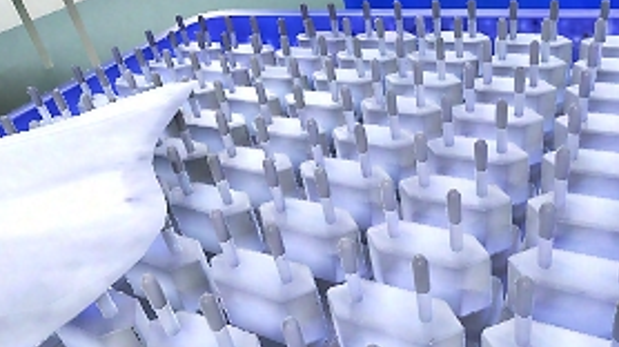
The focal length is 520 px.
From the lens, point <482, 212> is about 15 centimeters away.
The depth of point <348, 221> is 16 centimeters.
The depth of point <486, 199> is 15 centimeters.
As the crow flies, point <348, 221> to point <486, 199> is 4 centimeters.
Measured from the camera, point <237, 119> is 23 centimeters away.
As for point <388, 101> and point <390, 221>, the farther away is point <388, 101>.
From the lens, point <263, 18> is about 36 centimeters away.
